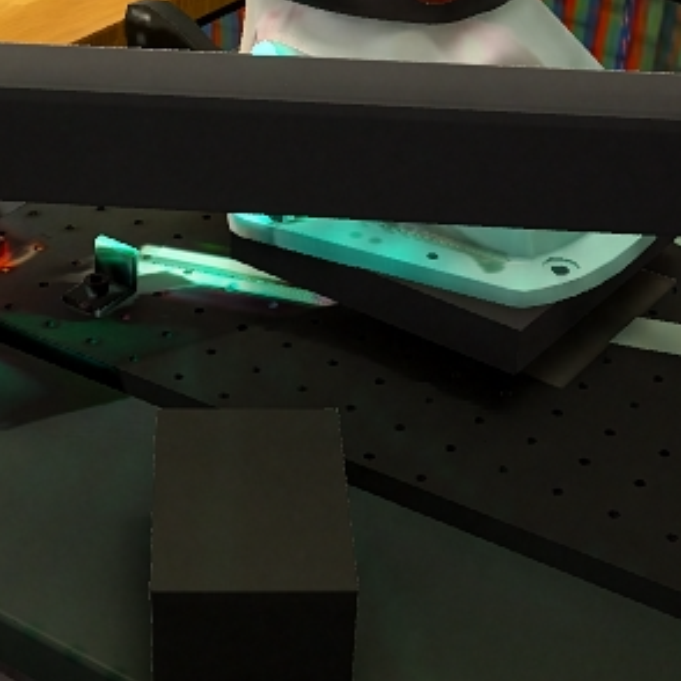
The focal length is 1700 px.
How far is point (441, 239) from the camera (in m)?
0.77
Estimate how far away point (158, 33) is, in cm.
102.0
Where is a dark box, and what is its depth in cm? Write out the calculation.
Location: (230, 624)
Edge pixels: (150, 554), (353, 554)
Apparent span = 353 - 150 = 203 px
Physical span ≈ 7.3 cm
Distance from the camera = focal length × physical span / apparent span = 1700 × 7.3 / 203 = 61.1 cm
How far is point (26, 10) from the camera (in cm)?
114.8
